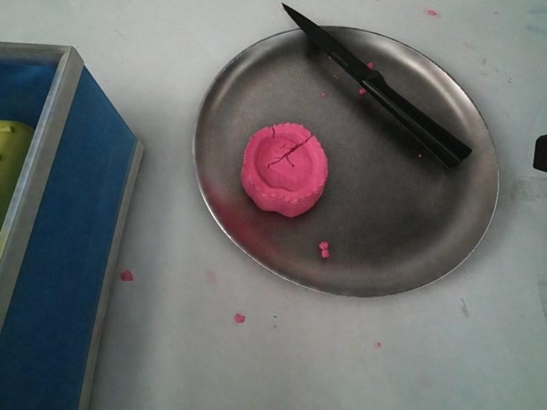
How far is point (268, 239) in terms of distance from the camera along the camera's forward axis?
0.21 meters

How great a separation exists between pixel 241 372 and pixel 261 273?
6.7 centimetres

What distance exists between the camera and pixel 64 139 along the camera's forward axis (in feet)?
0.47

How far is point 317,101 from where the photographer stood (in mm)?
257

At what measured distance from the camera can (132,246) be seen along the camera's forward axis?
20.5 centimetres

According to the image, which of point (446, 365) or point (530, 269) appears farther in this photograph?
point (530, 269)

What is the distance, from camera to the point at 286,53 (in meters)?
0.27

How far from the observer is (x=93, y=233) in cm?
17.2

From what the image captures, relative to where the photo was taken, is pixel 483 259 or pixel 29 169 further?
pixel 483 259

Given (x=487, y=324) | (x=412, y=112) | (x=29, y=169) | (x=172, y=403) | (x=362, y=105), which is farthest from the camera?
(x=362, y=105)

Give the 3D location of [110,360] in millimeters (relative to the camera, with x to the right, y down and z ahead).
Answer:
(-110, 105, 179)

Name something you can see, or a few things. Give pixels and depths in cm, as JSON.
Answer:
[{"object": "pink dough", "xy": [285, 202], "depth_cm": 19.9}, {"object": "black knife", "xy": [424, 126], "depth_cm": 23.0}]

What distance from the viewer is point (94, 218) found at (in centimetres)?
17.2

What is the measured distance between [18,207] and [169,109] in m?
0.16

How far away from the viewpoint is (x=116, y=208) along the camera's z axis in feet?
0.65

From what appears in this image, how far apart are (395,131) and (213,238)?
19.3cm

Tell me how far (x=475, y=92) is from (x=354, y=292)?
0.821 feet

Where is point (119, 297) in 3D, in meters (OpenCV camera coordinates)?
(-0.112, 0.067, 0.192)
